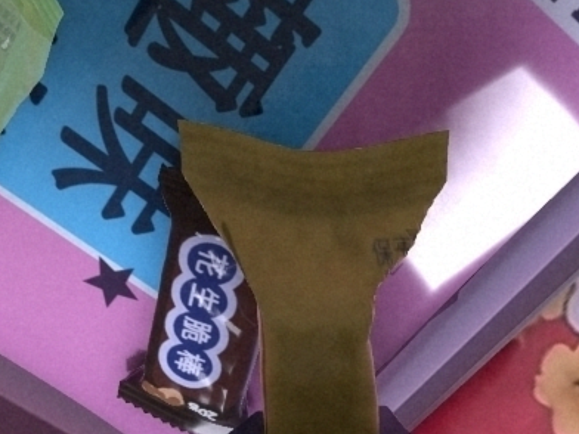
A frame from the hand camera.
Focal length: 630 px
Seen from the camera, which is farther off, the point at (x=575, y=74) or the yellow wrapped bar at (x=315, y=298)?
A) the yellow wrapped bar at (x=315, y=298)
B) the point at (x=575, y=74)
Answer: B
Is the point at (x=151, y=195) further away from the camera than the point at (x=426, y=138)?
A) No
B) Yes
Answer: B
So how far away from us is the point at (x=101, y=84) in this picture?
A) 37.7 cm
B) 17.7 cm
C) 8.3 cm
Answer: B
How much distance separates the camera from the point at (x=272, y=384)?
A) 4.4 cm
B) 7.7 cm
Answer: B
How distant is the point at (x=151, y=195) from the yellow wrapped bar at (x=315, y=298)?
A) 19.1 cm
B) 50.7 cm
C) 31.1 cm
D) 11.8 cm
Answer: D
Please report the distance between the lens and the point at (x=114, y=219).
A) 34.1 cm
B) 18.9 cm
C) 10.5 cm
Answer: B
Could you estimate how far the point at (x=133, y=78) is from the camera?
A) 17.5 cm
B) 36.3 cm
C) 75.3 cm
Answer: A
